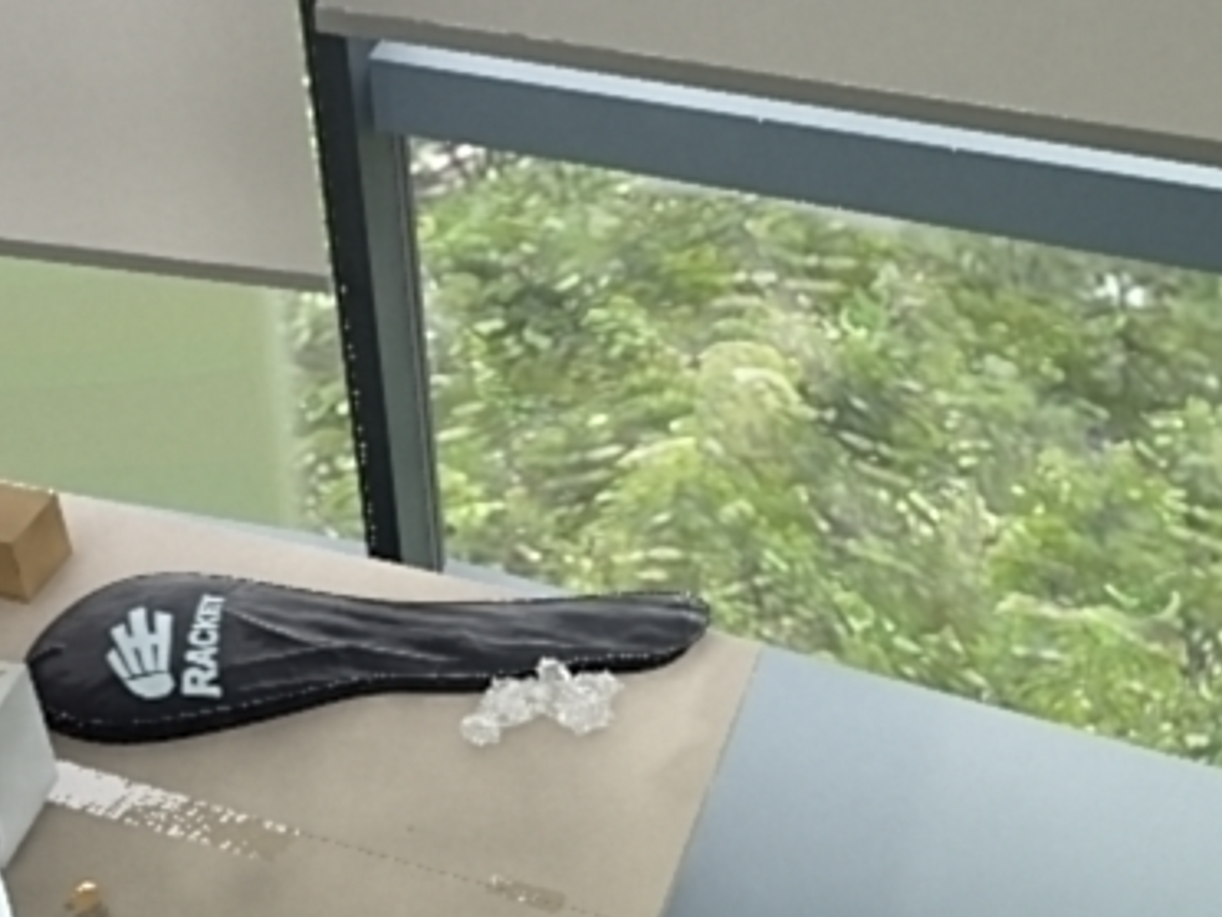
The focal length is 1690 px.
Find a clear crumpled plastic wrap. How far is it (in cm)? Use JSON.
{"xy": [573, 708], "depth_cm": 161.8}
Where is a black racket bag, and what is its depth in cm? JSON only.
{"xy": [179, 642], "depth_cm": 168.9}
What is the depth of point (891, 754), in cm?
199.9
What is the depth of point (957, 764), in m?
1.981
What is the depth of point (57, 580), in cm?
183.9
